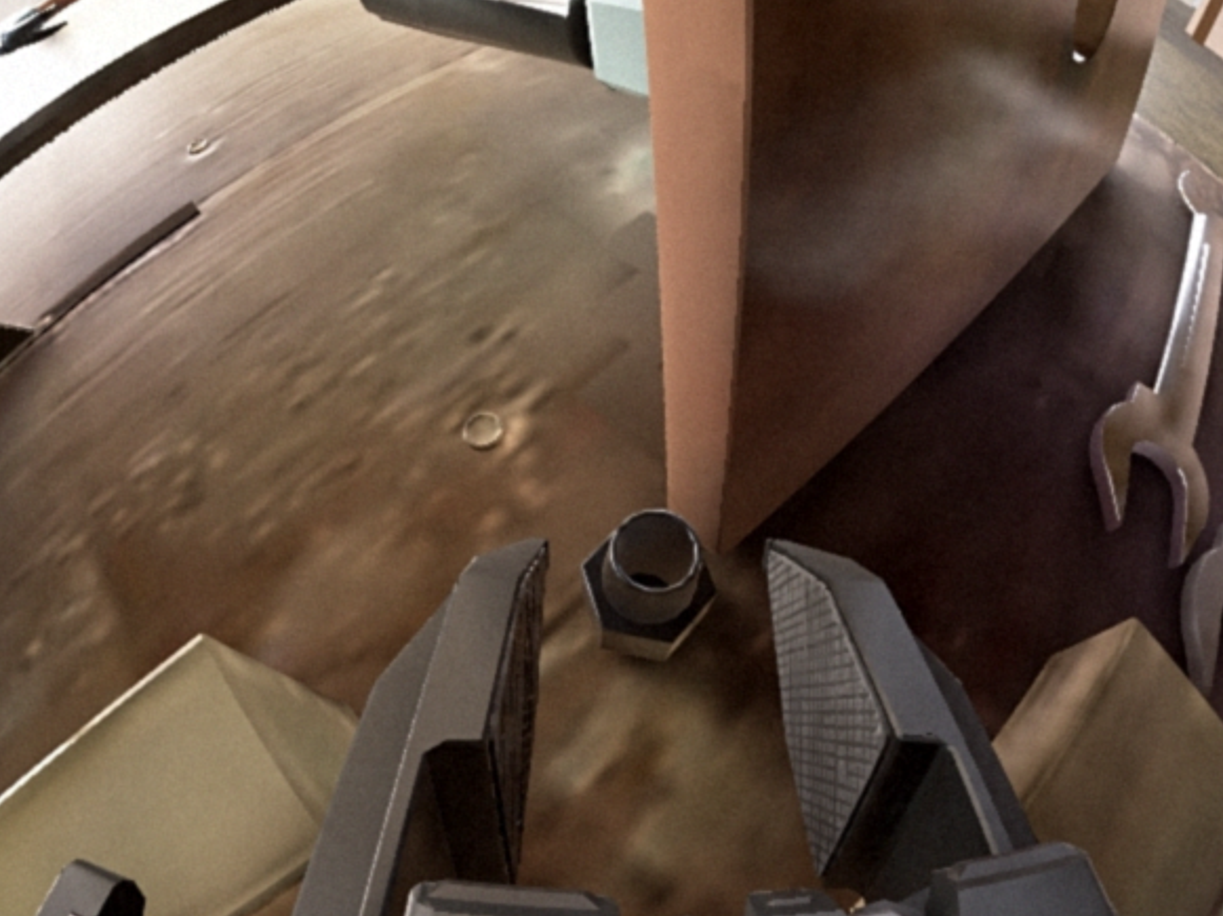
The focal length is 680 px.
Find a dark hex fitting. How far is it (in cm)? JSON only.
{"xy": [664, 624], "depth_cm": 11.4}
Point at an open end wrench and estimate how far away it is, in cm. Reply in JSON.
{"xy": [1163, 417], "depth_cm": 14.8}
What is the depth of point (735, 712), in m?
0.121
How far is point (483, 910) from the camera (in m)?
0.024
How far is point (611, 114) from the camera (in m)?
0.216
